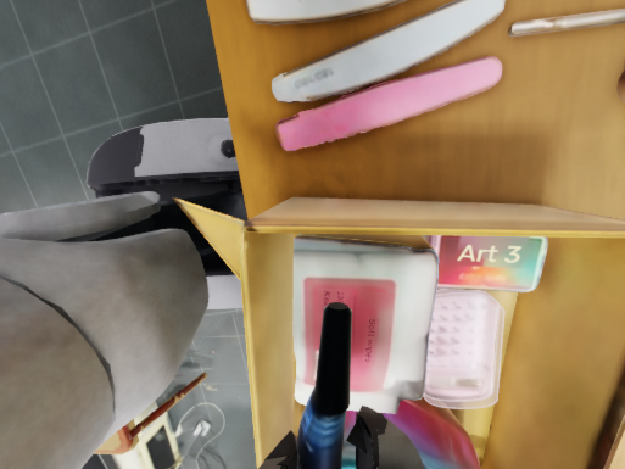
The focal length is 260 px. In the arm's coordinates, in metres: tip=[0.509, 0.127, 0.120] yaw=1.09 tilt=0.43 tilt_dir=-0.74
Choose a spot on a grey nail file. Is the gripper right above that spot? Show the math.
Grey nail file: pixel (375, 60)
Where the gripper would land: (331, 375)
Error right in the picture ≈ 0.027 m
Error up in the picture ≈ 0.231 m
Picture right, in the arm's axes = (cos(yaw), sin(yaw)) = (cos(1.09), sin(1.09)) = (0.462, 0.887)
Picture up, in the arm's axes = (-sin(yaw), cos(yaw)) = (-0.887, 0.462)
Move = error right × picture right + error up × picture up = 0.027 × (0.462, 0.887) + 0.231 × (-0.887, 0.462) = (-0.192, 0.131) m
Goal = tip + move = (0.509, 0.127) + (-0.192, 0.131) = (0.317, 0.258) m
Length of the move = √((-0.192)² + 0.131²) = 0.232 m
Lined up (within 0.02 m)? 0.232 ≥ 0.02, so no
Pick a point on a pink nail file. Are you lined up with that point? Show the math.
Pink nail file: pixel (334, 116)
Where the gripper would land: (331, 375)
Error right in the picture ≈ -0.005 m
Error up in the picture ≈ 0.191 m
Picture right, in the arm's axes = (cos(yaw), sin(yaw)) = (cos(1.09), sin(1.09)) = (0.462, 0.887)
Picture up, in the arm's axes = (-sin(yaw), cos(yaw)) = (-0.887, 0.462)
Move = error right × picture right + error up × picture up = -0.005 × (0.462, 0.887) + 0.191 × (-0.887, 0.462) = (-0.172, 0.084) m
Goal = tip + move = (0.509, 0.127) + (-0.172, 0.084) = (0.337, 0.211) m
Length of the move = √((-0.172)² + 0.084²) = 0.191 m
Lined up (within 0.02 m)? 0.191 ≥ 0.02, so no
